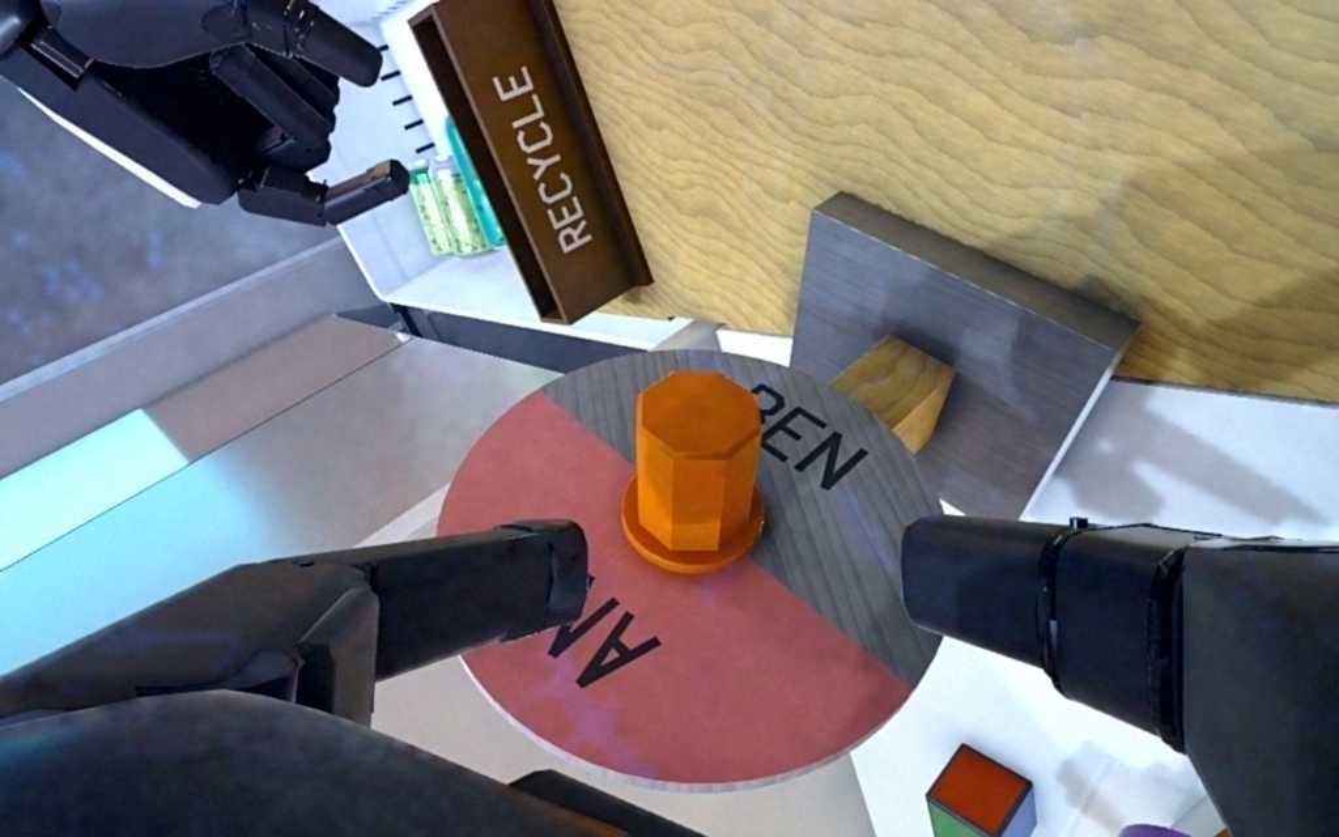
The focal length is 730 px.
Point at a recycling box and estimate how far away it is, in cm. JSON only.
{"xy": [572, 192], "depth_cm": 31.9}
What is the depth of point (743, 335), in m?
0.318
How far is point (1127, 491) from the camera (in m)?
0.223
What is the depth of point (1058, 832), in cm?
34.9
